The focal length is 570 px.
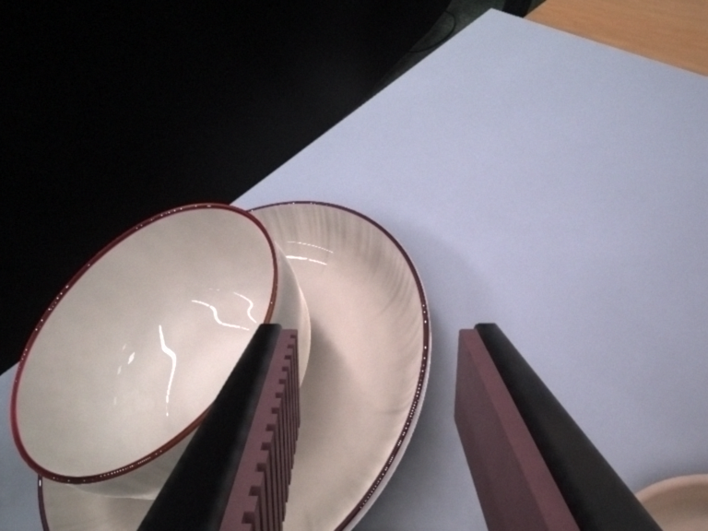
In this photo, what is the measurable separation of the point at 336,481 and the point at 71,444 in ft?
0.336

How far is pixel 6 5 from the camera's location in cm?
92.8

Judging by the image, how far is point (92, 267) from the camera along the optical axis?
246 mm

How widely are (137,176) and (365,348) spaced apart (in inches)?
44.33

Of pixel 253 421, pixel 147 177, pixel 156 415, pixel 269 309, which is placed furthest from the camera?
pixel 147 177

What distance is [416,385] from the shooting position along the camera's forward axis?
0.642 feet

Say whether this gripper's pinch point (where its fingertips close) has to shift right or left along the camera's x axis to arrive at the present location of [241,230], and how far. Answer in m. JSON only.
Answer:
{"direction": "left", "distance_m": 0.052}

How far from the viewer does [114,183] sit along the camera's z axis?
1.207m

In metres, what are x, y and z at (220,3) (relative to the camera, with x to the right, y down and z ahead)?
(-0.265, -0.521, 1.125)

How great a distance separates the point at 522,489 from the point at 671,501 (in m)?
0.129

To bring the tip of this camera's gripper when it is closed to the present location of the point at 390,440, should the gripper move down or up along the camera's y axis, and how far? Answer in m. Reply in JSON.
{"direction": "down", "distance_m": 0.041}

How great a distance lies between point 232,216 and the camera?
0.231 metres

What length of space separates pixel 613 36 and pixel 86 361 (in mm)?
344

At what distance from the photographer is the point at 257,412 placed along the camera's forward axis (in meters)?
0.077

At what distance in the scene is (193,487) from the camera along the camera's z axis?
0.200ft

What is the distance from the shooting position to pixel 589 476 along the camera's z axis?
6.3 centimetres

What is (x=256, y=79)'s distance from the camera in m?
1.286

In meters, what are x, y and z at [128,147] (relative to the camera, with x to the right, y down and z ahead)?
(-0.472, -0.248, 1.187)

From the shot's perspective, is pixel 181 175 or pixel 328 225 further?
pixel 181 175

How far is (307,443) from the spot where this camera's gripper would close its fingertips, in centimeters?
13.0

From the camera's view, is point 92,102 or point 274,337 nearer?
point 274,337

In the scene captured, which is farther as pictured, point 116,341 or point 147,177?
point 147,177

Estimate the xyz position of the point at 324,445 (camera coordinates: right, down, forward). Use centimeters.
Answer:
(-1.2, 7.0, 22.1)

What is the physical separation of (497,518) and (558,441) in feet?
0.052

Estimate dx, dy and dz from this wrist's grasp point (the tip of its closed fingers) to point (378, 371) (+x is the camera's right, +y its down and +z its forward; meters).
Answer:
(0.005, 0.022, 0.125)

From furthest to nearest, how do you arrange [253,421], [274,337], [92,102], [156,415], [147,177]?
[147,177], [92,102], [156,415], [274,337], [253,421]

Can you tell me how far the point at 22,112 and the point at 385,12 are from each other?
0.871 m
